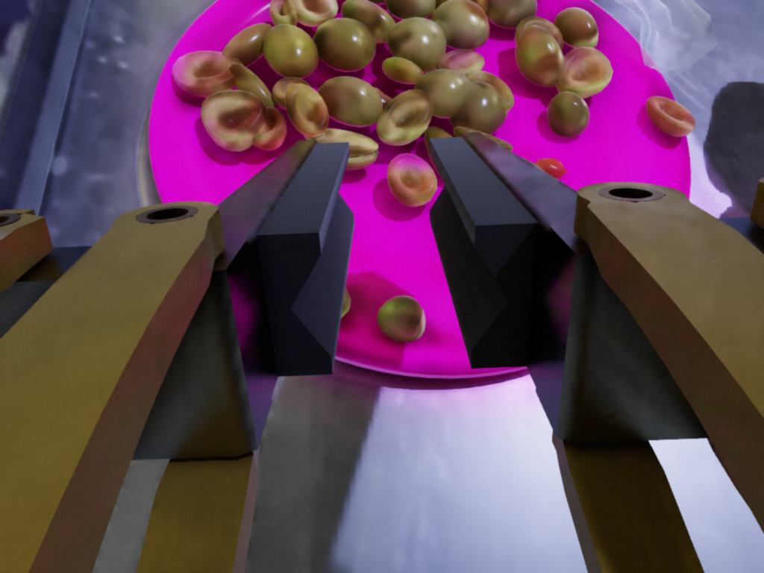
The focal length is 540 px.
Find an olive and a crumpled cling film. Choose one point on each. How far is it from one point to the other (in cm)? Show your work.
Olive: at (294, 42), depth ≈ 17.5 cm
Crumpled cling film: at (676, 36), depth ≈ 19.0 cm
Gap in the image plane ≈ 13.2 cm
Depth gap = 19.0 − 17.5 = 1.5 cm
Total distance = √(gap in the image plane² + depth gap²) = √(13.2² + 1.5²) = 13.3 cm
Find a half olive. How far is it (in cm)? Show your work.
Location: (418, 177)
Edges: (391, 160), (430, 199)
Size in the image = √((430 − 391)² + (199 − 160)²) = 55 px
True size ≈ 1.7 cm
Distance from the camera = focal length × true size ÷ size in the image = 540 × 1.7 ÷ 55 = 16.7 cm
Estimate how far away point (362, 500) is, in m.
0.129
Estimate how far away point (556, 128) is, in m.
0.183
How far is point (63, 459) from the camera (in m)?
0.021
